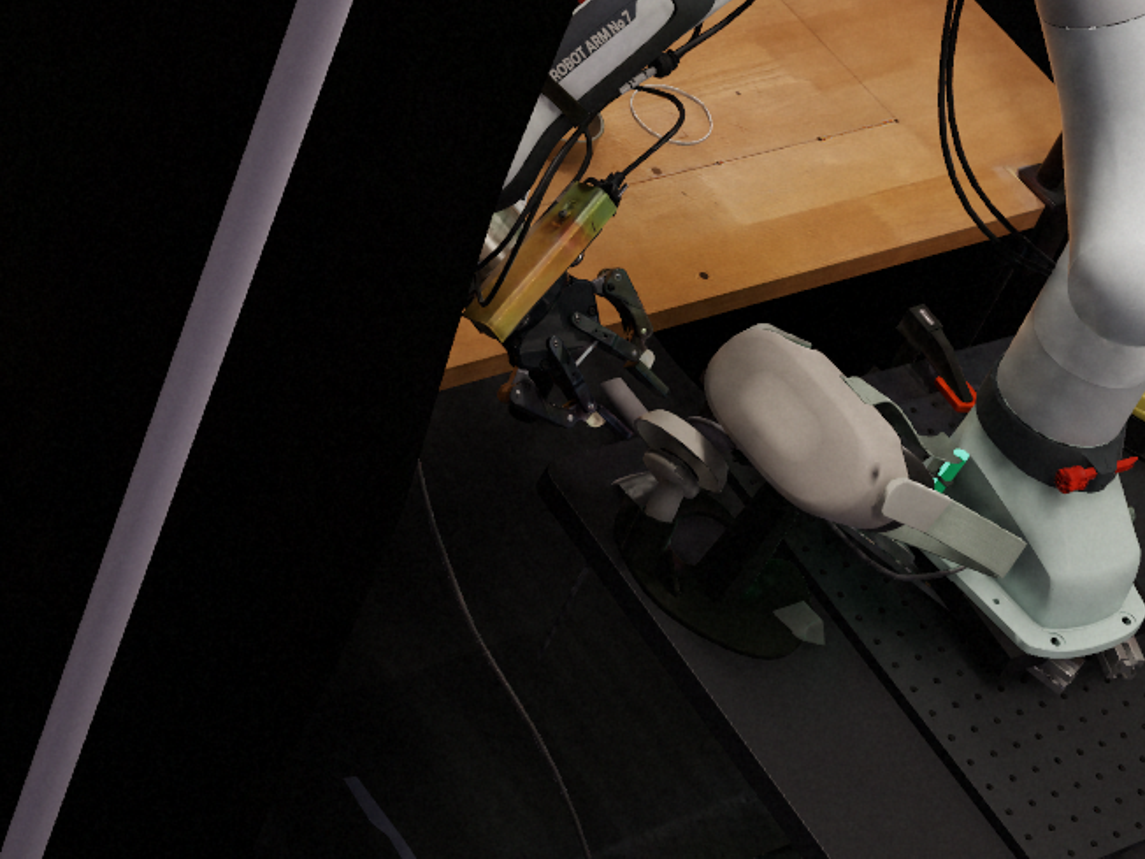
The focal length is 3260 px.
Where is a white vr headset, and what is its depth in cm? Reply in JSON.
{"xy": [836, 433], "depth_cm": 244.2}
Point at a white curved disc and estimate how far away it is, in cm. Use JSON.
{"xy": [668, 461], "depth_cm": 255.2}
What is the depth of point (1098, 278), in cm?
238.5
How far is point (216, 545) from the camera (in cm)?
231.6
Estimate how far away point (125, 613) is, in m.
2.213
